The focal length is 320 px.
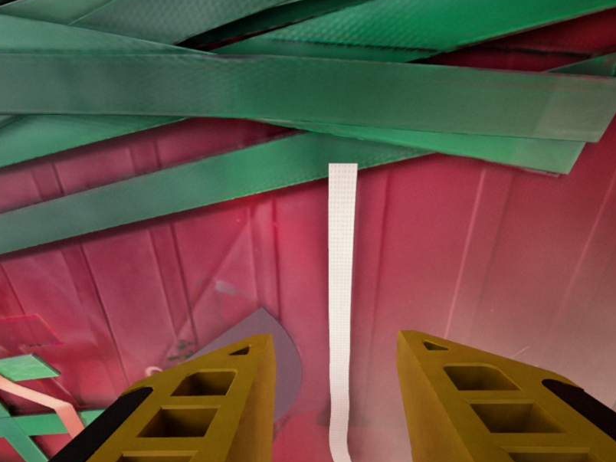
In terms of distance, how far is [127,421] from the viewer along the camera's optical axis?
0.053 metres

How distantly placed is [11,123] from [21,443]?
19.3 cm

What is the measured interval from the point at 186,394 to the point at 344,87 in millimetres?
84

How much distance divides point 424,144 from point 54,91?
0.110 meters

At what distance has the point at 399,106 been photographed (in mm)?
88

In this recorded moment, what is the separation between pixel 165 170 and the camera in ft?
0.348

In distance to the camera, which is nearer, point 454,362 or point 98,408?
point 454,362

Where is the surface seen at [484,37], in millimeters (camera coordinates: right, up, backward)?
(46, 51, -84)

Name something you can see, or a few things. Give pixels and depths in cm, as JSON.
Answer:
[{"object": "green strip", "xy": [368, 96], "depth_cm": 8.7}, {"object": "white strip", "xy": [344, 244], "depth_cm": 10.8}]

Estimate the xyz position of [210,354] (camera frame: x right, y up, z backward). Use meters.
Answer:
(-0.024, -0.030, -0.076)

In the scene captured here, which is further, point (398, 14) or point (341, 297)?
point (341, 297)

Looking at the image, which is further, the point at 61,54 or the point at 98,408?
the point at 98,408

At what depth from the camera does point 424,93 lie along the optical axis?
0.086 m

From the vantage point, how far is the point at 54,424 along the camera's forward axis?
17.1 centimetres

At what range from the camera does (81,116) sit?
9.9cm

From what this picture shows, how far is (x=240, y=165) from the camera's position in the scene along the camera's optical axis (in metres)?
0.104

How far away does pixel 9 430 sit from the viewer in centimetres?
17.5

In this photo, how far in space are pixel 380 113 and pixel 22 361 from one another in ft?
0.554
